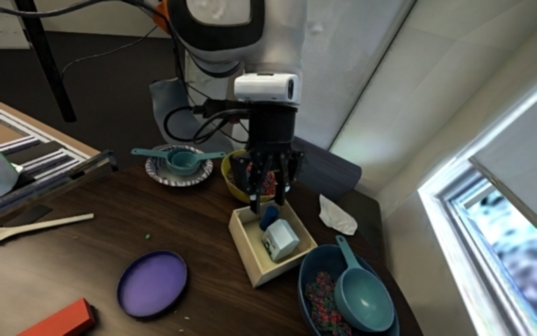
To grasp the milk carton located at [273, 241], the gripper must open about 7.1 cm.
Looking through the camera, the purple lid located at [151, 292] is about 29.1 cm away.
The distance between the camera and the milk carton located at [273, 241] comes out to 36.5 cm.
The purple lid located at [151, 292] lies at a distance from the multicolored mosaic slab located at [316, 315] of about 27.2 cm.
